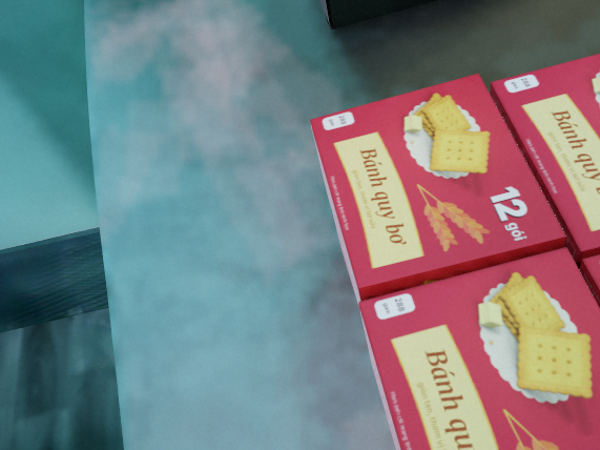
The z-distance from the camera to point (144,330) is 447 mm.
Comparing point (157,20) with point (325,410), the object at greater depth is point (157,20).
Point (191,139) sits 543 mm from the camera.
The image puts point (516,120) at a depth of 340 mm.
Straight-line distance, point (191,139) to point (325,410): 245 mm.
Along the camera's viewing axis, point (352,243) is 310 mm out.
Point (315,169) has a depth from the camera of 502 mm.
